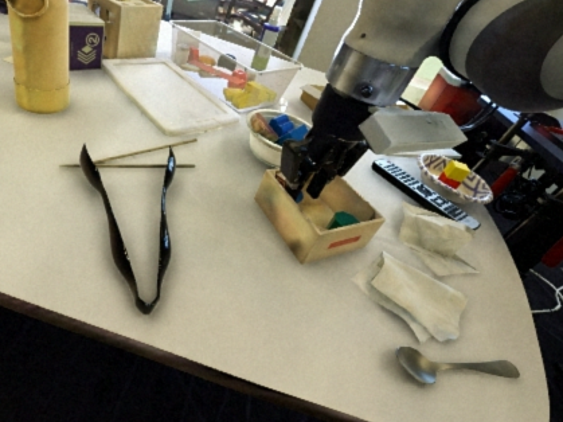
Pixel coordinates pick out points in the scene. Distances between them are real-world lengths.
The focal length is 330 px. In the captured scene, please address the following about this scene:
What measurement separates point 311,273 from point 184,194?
212 mm

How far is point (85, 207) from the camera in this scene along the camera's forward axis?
1.327 ft

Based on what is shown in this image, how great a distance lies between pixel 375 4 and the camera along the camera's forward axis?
1.106ft

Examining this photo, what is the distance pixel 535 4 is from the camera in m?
0.290

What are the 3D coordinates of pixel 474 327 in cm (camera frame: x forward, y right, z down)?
(55.5, 23.1, 13.9)

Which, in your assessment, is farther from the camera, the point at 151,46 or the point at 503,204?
the point at 503,204

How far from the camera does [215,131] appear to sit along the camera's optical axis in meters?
0.667

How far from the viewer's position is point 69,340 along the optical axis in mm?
947

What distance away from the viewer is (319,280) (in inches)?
19.49

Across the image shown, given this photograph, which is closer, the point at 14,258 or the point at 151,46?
the point at 14,258

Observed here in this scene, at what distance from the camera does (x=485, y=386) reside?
49.0cm

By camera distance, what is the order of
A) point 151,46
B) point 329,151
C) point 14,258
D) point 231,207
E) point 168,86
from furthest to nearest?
point 151,46
point 168,86
point 231,207
point 329,151
point 14,258

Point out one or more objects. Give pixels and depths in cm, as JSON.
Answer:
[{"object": "crumpled paper towel", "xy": [426, 235], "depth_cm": 62.8}, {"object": "water bottle", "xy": [38, 90], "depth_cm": 45.7}, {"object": "clear bin", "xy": [273, 67], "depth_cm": 85.7}]

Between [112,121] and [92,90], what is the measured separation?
12.7 centimetres

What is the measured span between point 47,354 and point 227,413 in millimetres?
543

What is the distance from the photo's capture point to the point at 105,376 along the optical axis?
942 mm

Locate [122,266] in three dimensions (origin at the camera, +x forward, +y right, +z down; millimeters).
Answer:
(352, -182, 60)

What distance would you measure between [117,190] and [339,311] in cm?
33.8
